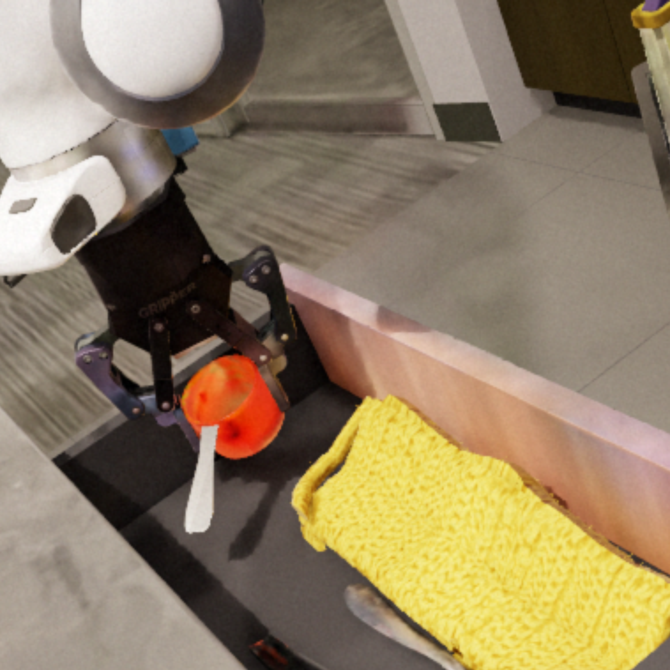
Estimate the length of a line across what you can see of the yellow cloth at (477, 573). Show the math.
Actual size ≈ 9.6 cm
Endpoints: (431, 632), (545, 489)
Size in the image = √((545 - 431)² + (632 - 489)²) = 183 px
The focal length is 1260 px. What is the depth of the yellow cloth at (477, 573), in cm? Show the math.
Depth = focal length · actual size / size in the image = 1260 · 9.6 / 183 = 66.1 cm
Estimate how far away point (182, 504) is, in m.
0.876
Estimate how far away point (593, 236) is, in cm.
252.7
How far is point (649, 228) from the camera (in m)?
2.460
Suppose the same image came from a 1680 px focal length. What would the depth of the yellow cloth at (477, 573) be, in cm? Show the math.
Depth = focal length · actual size / size in the image = 1680 · 9.6 / 183 = 88.1 cm
